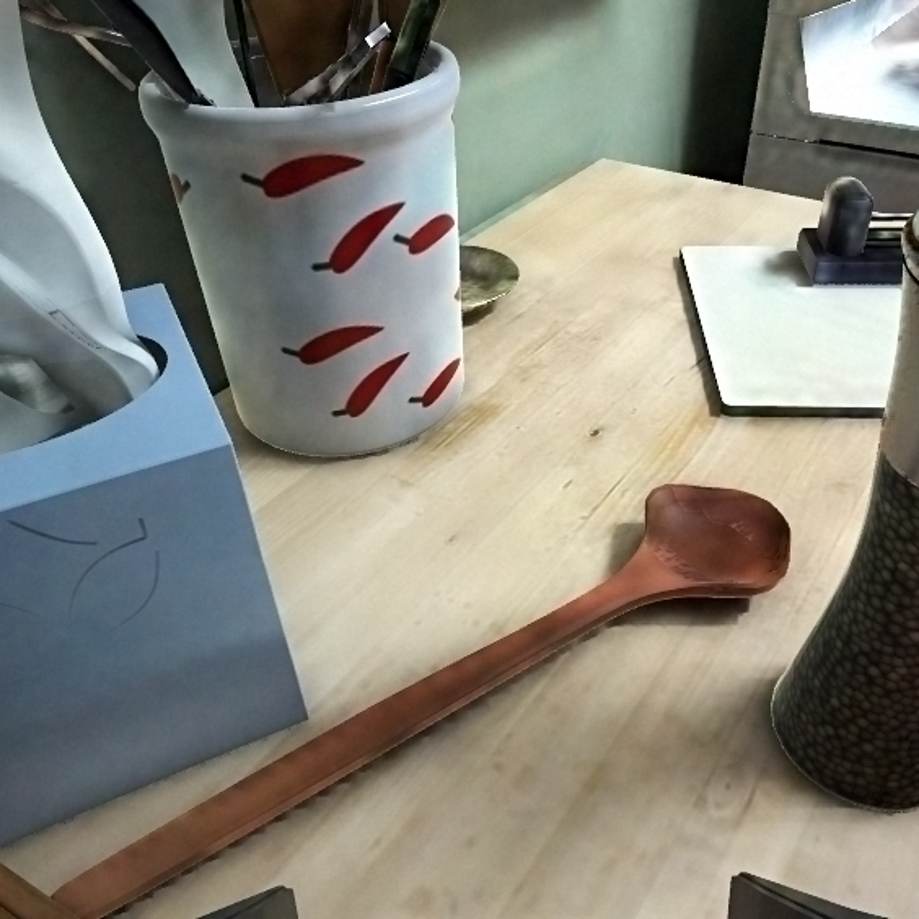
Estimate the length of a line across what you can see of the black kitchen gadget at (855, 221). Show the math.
Actual size ~ 6.3 cm
Edges: (846, 283), (861, 182)
Size in the image = sqrt((861 - 846)**2 + (283 - 182)**2) = 102 px
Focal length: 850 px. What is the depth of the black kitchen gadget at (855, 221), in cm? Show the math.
Depth = focal length * actual size / size in the image = 850 * 6.3 / 102 = 52.5 cm
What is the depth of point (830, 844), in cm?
27.6
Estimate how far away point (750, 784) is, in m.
0.293
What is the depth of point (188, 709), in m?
0.287
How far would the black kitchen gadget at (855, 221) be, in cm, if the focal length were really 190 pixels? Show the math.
Depth = focal length * actual size / size in the image = 190 * 6.3 / 102 = 11.7 cm
